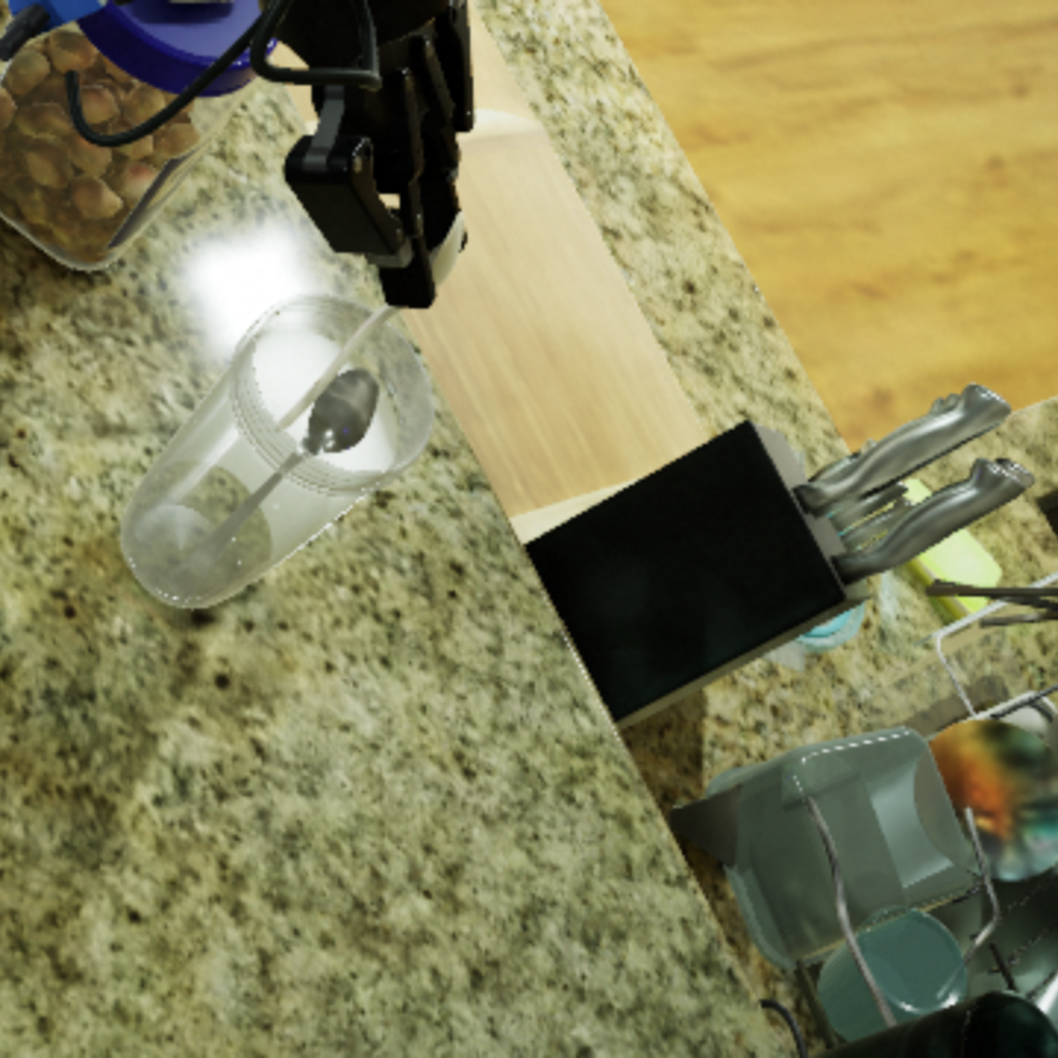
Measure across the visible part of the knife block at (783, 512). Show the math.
True span ~ 13.6 cm
Endpoints: (737, 424), (839, 617)
Span in the image = sqrt((839 - 737)**2 + (617 - 424)**2) = 218 px
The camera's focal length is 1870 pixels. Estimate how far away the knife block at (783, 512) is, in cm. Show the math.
Distance from the camera = focal length * true span / span in the image = 1870 * 13.6 / 218 = 116.7 cm
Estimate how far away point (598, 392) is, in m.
1.370
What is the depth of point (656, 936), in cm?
106.9
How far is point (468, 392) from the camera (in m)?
1.299
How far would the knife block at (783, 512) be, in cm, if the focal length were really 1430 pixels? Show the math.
Distance from the camera = focal length * true span / span in the image = 1430 * 13.6 / 218 = 89.2 cm
